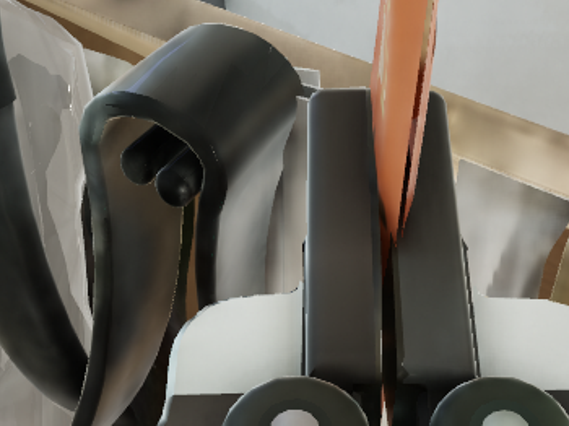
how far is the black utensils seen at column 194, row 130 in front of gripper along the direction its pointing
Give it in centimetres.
About 1.6 centimetres.
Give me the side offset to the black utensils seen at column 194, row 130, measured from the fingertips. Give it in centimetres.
Left by 2.3 centimetres.
